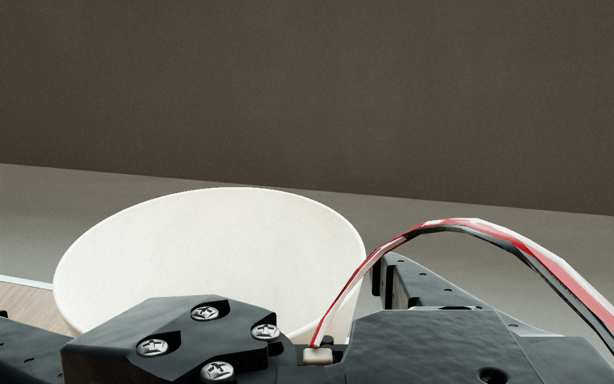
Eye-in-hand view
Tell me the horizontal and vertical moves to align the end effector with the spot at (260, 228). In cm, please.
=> left: 1.5 centimeters and up: 0.3 centimeters
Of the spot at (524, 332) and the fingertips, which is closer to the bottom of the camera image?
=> the spot at (524, 332)
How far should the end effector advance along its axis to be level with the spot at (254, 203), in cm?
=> 1.6 centimeters
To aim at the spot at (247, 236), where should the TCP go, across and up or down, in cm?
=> left: 1.9 centimeters and up: 0.1 centimeters
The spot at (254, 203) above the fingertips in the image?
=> yes
